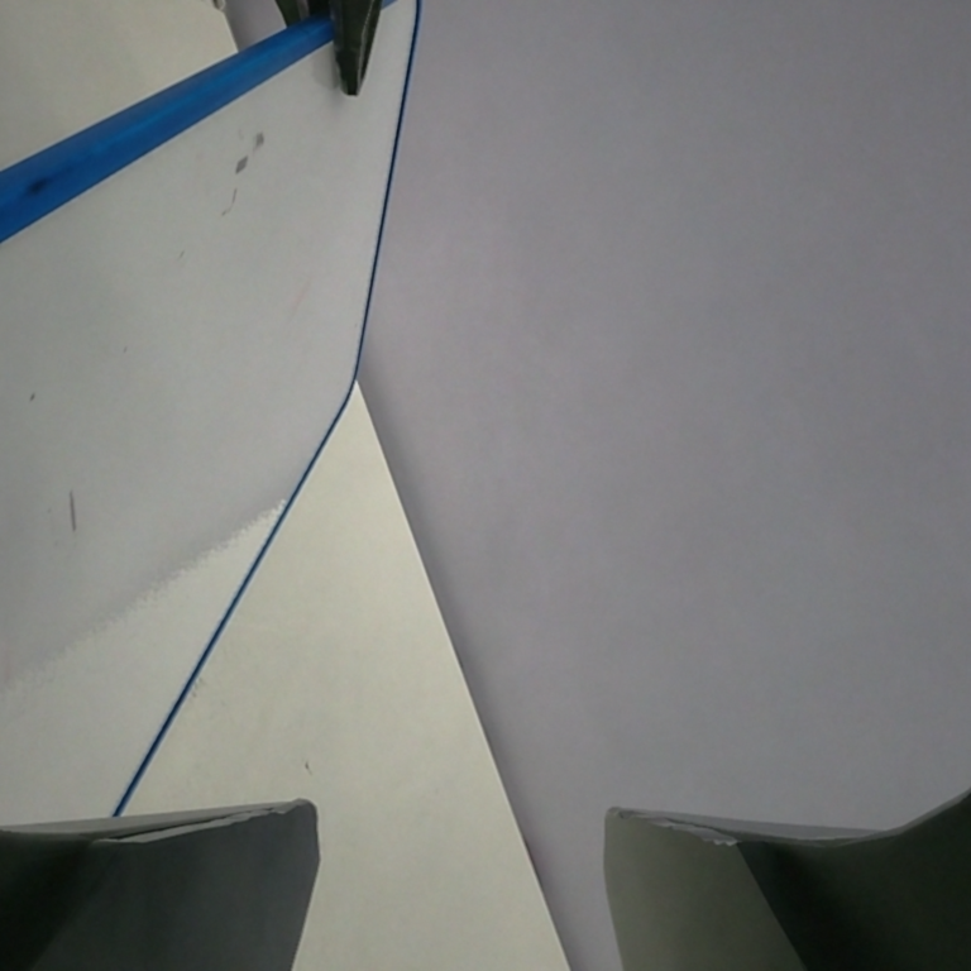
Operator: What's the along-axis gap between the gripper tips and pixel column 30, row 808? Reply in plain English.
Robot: Approx. 47 millimeters.
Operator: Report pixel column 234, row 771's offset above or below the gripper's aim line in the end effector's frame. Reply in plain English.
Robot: It's 208 millimeters down in the gripper's frame.
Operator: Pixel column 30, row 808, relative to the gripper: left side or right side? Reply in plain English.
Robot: I'd say left.
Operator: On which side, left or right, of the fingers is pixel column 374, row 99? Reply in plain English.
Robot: Pretty sure it's left.
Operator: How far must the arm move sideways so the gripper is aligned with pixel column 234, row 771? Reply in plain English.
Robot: 139 millimeters left.
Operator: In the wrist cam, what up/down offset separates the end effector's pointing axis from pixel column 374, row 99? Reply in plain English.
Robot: Nudge it 128 millimeters up.
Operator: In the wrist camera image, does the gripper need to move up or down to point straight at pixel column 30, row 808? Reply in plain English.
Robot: The answer is down.
